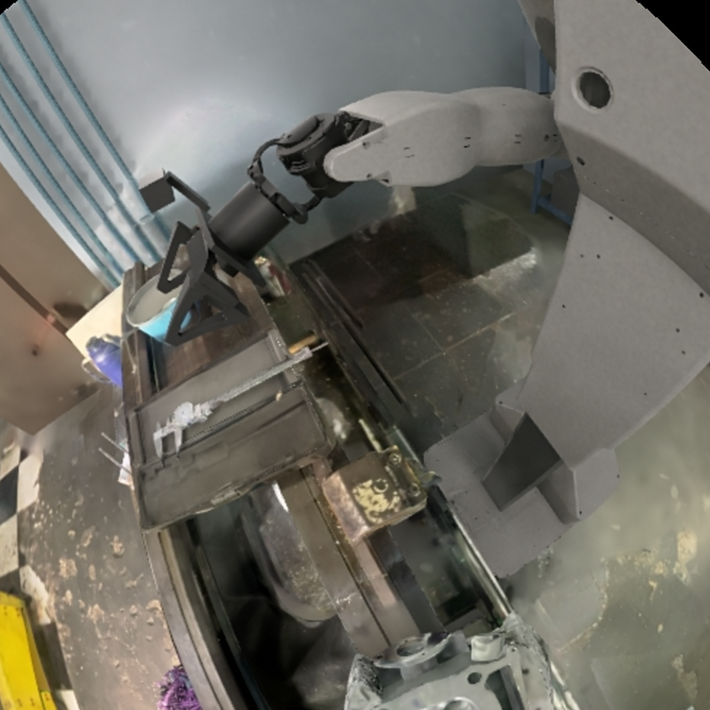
(1) The worn metal stop block seen at 359,495: less than 70cm from camera? Return a boolean.
Solution: true
(2) What's the as-the-crow-flies distance from the worn metal stop block seen at 359,495 to the flat grey tray seen at 236,459?
Solution: Going straight from the worn metal stop block seen at 359,495 to the flat grey tray seen at 236,459 covers 18.0cm.
(3) Tell me the distance from the camera to the light grey engine casing seen at 489,697.
Solution: The light grey engine casing seen at 489,697 appears at a camera distance of 16.2cm.
(4) Let me know the depth of point 496,490.
Solution: In camera coordinates, point 496,490 has a depth of 88.2cm.
(5) Estimate the distance from the camera to the flat grey tray seen at 236,459.
Solution: From the viewpoint of this photo, the flat grey tray seen at 236,459 is 42.7cm away.
(6) From where this photo was taken, how far away is point 408,671?
Solution: Point 408,671 appears at a camera distance of 21.0cm.
(7) Looking at this photo, would you say point 240,405 is nearer to the camera than point 326,145? Return a boolean.
Solution: false
